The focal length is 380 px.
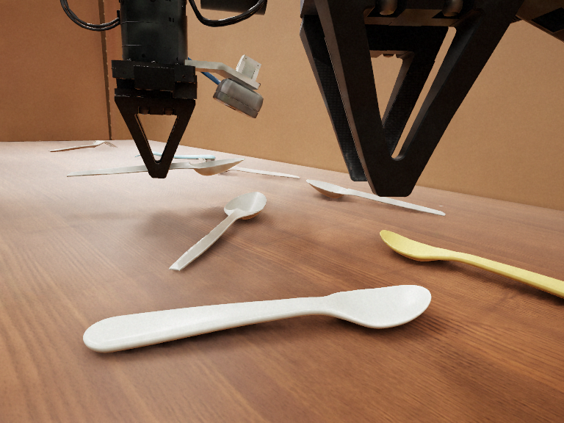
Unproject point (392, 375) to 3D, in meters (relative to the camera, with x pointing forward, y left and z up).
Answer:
(0.147, -0.043, -0.064)

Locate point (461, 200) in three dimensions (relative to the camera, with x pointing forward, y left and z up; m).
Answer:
(0.482, -0.231, 0.014)

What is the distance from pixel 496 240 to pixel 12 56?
1.089m

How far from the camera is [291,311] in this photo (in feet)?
0.552

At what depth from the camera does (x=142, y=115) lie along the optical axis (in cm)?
116.2

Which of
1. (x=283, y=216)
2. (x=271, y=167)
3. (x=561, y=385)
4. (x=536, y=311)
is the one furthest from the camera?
(x=271, y=167)

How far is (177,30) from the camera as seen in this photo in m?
0.323

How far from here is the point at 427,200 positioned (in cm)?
47.7

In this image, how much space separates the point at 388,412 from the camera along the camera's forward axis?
0.128 m

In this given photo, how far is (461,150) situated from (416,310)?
41.4 cm

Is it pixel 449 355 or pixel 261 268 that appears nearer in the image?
pixel 449 355

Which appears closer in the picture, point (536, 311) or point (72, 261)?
point (536, 311)

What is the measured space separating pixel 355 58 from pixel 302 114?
2.026 ft

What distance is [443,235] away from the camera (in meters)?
0.331

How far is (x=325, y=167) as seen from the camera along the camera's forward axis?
70.3 centimetres

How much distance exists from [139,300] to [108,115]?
105.0cm

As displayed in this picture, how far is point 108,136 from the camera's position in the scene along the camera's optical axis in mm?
1101
